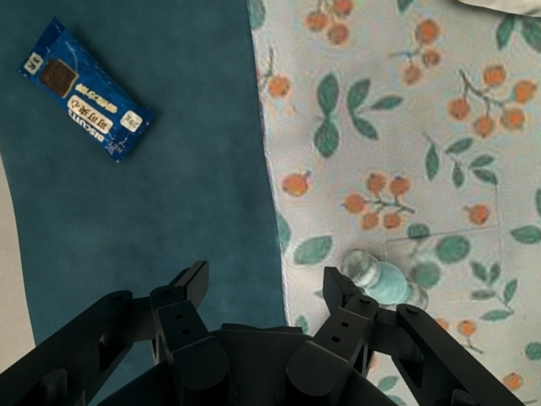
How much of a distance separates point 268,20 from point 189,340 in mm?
255

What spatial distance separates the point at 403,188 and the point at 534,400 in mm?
284

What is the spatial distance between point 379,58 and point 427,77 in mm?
50

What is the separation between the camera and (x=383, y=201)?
21.8cm

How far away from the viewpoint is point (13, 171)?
0.220 metres

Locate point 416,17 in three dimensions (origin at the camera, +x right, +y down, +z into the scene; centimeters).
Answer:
(13.6, -17.4, 19.8)

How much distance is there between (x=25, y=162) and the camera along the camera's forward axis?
219 mm

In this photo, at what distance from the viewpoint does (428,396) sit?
7.4 cm

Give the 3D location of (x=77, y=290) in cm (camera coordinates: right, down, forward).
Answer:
(-21.3, 9.6, 23.5)

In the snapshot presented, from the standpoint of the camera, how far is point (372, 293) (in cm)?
19.8

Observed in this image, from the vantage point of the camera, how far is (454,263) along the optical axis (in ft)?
0.737

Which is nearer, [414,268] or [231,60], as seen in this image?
[231,60]

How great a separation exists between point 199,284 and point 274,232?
4.30 inches

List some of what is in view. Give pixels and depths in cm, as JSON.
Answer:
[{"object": "blue cookie packet", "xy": [123, 126], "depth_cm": 19.8}]

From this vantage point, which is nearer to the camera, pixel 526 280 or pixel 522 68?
pixel 522 68

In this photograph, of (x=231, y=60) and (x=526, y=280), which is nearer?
(x=231, y=60)

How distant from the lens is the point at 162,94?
0.687 ft

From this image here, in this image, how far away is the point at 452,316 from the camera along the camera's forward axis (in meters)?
0.231
